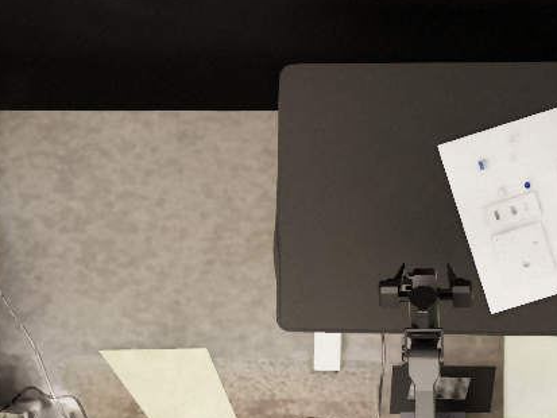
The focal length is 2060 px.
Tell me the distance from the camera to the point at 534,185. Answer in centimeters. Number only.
447
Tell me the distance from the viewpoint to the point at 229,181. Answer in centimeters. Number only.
544
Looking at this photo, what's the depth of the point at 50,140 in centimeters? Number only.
551
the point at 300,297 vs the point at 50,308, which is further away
point at 50,308
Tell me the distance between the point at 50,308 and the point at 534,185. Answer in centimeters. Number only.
155
